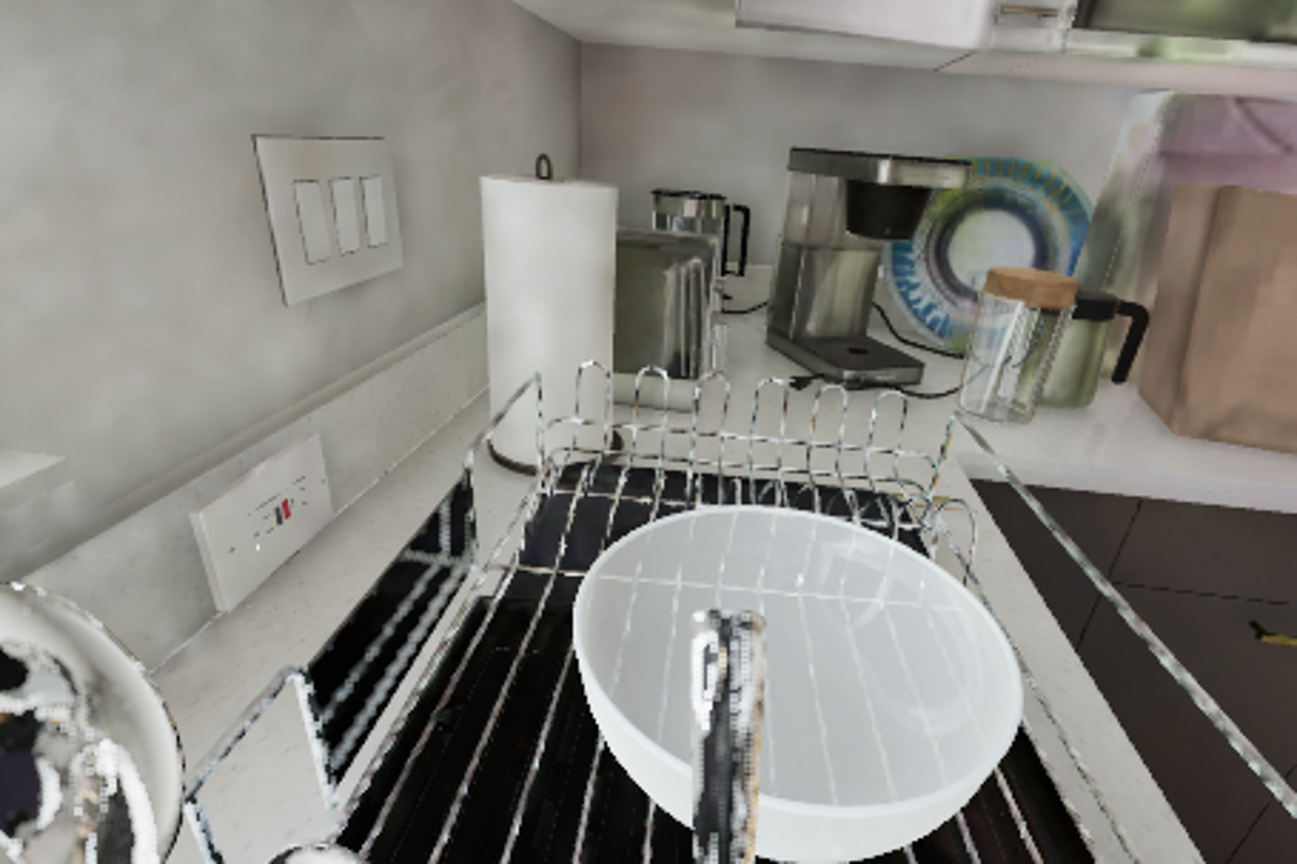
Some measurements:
Operator: Okay, and how long is the glass jar near column 1021, row 337? (in cm) Round it.
Robot: 22 cm
